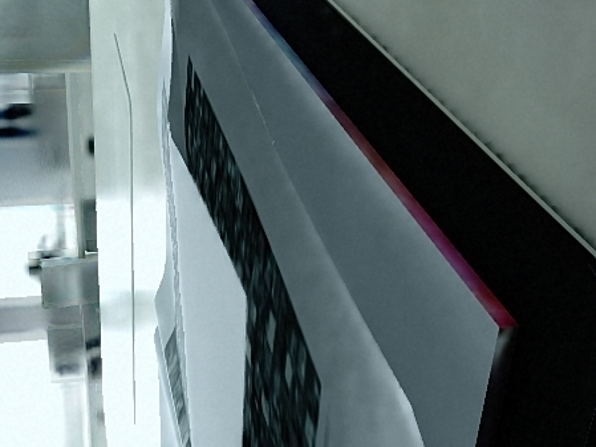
**Quick one: the point at <434, 437> nearer the lens than the point at <329, 292>?
a: Yes
b: No**
a

**Quick one: the point at <528, 247> nearer the lens than the point at <276, 117>?
a: No
b: Yes**
b

**Quick one: the point at <340, 52> nearer the lens than the point at <124, 130>?
a: No
b: Yes**
b

**I want to know how far the point at <203, 272> is from the camera.
a: 28 cm
b: 14 cm**
b

